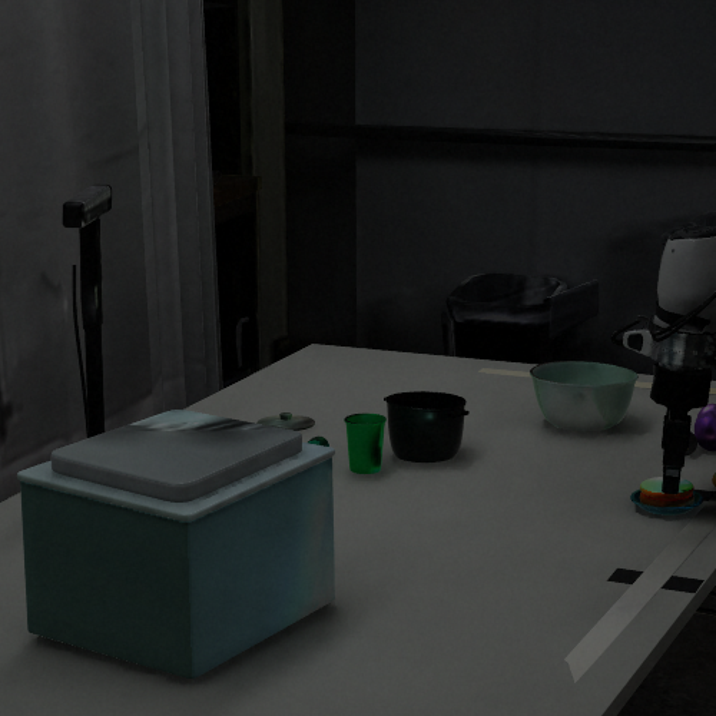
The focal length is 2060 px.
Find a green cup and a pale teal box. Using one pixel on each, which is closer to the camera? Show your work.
Green cup: at (367, 436), depth ≈ 294.0 cm
Pale teal box: at (192, 503), depth ≈ 221.3 cm
Compare the depths: 221.3 < 294.0
Answer: pale teal box
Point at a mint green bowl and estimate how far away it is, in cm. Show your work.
Location: (590, 393)
Edges: (535, 395), (632, 395)
Size in pixels = 632 - 535 = 97 px
True size ≈ 14.5 cm
Depth = focal length * true size / size in pixels = 2060 * 14.5 / 97 = 307.9 cm
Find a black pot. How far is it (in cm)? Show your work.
Location: (413, 433)
Edges: (388, 426), (463, 426)
Size in pixels = 463 - 388 = 75 px
True size ≈ 10.9 cm
Depth = focal length * true size / size in pixels = 2060 * 10.9 / 75 = 299.4 cm
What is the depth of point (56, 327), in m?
3.203
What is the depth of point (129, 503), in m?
2.218
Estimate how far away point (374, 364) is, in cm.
360.3
